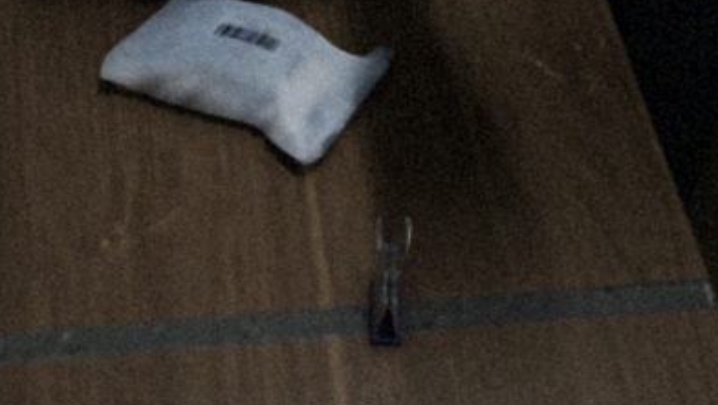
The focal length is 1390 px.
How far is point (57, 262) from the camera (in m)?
0.834
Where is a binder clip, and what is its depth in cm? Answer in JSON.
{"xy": [380, 314], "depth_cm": 76.9}
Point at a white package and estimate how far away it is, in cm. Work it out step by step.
Location: (200, 37)
Endpoints: (146, 21), (354, 111)
Apparent span = √((354 - 146)² + (111 - 21)²) = 227 px
Real span ≈ 15.7 cm
Depth = focal length × real span / apparent span = 1390 × 15.7 / 227 = 96.1 cm
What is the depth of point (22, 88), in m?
0.927
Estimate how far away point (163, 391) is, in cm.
77.4
